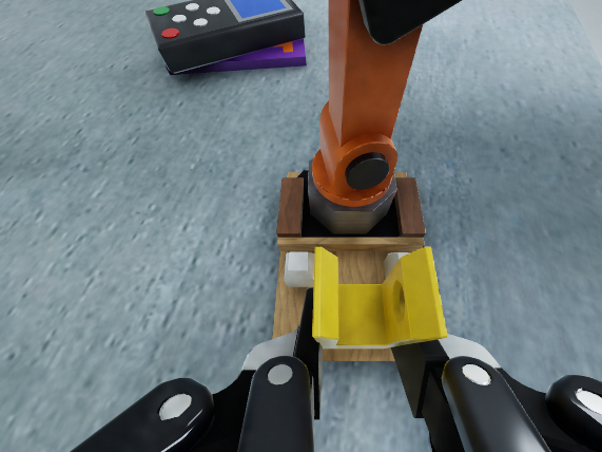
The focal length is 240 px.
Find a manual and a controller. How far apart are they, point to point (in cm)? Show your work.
Manual: at (280, 57), depth: about 19.3 cm
Controller: at (280, 21), depth: about 18.5 cm
Gap across the image: about 2.1 cm
Depth gap = 19.3 - 18.5 = 0.8 cm
Total distance = sqrt(gap across the image^2 + depth gap^2) = sqrt(2.1^2 + 0.8^2) = 2.2 cm
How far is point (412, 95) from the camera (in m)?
0.185
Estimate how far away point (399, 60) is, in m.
0.060
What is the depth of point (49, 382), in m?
0.105
